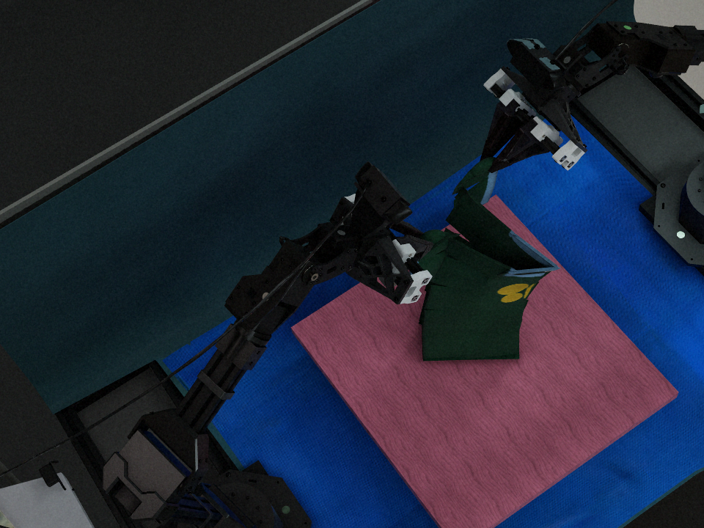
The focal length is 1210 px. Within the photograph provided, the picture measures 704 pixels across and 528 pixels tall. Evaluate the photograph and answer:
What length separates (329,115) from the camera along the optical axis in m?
1.894

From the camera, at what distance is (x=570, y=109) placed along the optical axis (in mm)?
2183

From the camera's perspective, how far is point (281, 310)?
1.417 m

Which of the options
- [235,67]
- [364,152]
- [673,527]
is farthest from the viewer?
[235,67]

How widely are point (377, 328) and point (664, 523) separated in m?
1.002

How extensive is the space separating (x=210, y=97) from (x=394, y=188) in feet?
1.434

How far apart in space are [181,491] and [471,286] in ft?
1.638

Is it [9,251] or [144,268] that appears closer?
[9,251]

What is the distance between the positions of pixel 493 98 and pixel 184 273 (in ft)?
2.079

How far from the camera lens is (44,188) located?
1.654 metres

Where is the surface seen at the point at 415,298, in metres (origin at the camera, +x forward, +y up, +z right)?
(1.475, -0.041, 0.077)

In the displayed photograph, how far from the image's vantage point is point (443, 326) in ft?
5.902

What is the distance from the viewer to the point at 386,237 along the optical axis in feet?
4.770

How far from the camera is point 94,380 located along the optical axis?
79.00 inches

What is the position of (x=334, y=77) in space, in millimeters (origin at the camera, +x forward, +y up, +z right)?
(1828, 281, -27)

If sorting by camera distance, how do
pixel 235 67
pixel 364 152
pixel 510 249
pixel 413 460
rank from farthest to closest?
pixel 235 67
pixel 364 152
pixel 413 460
pixel 510 249

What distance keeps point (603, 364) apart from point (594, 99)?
0.583 metres

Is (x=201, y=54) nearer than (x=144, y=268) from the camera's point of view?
No

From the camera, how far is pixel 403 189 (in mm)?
2138

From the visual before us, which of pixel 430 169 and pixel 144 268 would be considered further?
pixel 430 169

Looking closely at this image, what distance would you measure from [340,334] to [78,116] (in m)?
1.572

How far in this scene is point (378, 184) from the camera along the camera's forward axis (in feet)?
4.570

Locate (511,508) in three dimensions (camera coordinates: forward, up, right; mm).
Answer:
(1766, -354, 231)
